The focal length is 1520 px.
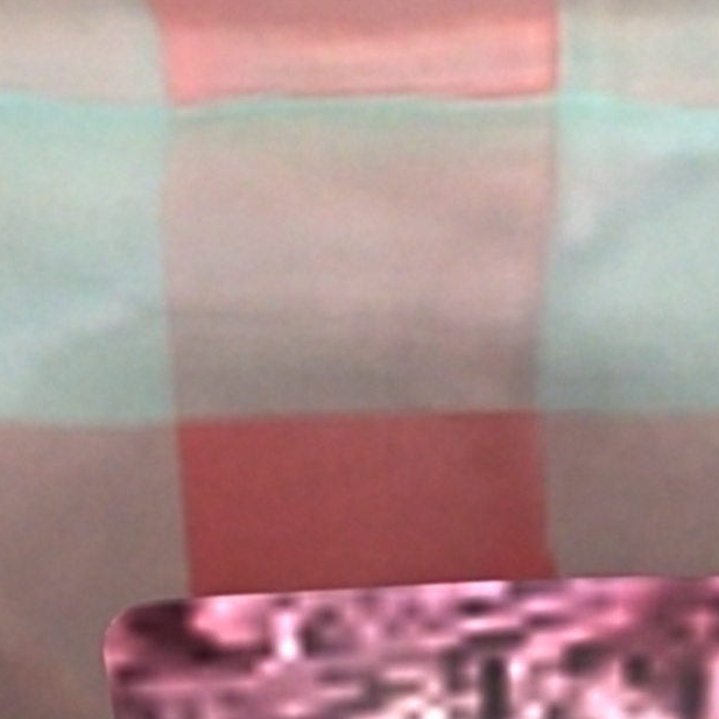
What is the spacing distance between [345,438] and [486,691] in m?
0.076

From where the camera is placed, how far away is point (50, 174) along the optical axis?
14.9 cm

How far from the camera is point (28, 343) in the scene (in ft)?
0.511

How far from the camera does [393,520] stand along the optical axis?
162 millimetres

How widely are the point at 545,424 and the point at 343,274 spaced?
0.087 feet

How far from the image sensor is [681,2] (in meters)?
0.140

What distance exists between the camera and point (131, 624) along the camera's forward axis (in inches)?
3.18

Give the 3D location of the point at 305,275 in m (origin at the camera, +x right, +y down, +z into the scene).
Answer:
(-0.005, -0.008, 0.152)

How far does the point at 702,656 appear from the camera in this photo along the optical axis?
0.083 metres

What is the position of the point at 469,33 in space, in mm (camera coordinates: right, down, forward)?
(10, -31, 142)

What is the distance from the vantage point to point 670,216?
14.8cm

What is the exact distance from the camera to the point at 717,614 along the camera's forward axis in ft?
0.266

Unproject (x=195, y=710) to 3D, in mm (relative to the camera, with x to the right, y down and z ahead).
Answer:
(-9, 19, 84)

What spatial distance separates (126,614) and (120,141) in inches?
3.00

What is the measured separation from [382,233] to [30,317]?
3.7cm

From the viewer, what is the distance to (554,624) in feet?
0.268
